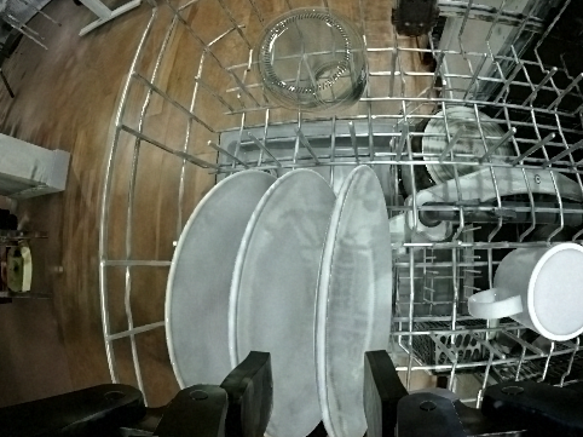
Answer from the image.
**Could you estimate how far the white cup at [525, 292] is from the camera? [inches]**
6.7 in

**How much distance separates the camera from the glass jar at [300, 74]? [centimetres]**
16.5 cm

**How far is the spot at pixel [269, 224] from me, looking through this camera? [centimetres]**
16.7 cm

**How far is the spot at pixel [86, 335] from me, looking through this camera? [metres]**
1.106 m

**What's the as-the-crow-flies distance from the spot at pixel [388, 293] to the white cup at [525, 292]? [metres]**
0.139 m

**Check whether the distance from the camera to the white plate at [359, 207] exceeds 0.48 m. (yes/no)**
no

